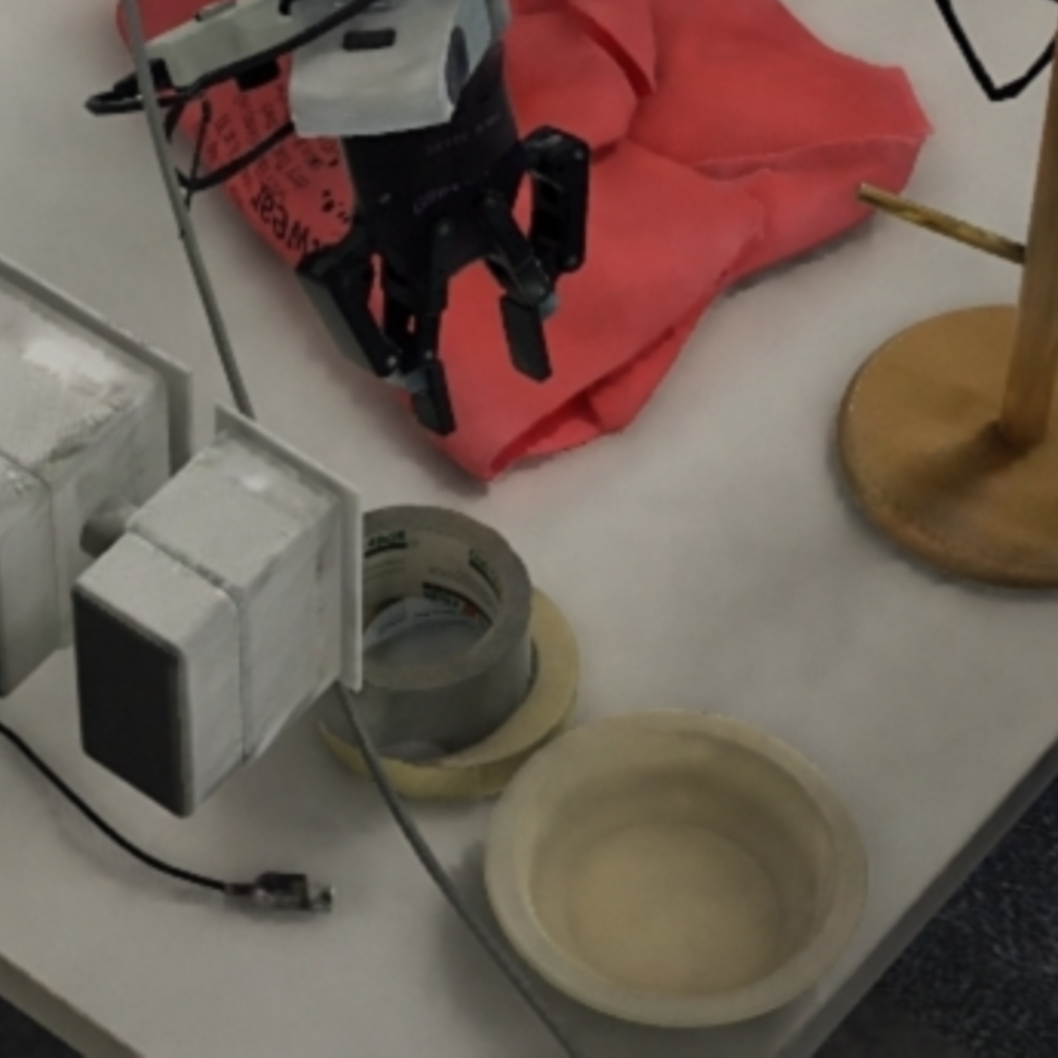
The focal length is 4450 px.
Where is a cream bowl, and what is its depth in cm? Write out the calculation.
Location: (706, 851)
Edges: (484, 867), (867, 867)
Apparent size = 867 - 484 = 383 px
Physical size: about 15.9 cm
Depth = focal length * physical size / apparent size = 4450 * 15.9 / 383 = 184.7 cm
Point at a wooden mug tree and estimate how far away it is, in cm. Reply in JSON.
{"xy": [1010, 421], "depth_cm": 202.0}
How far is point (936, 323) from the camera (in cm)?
207.9
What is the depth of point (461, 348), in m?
2.054
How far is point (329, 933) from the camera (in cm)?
188.2
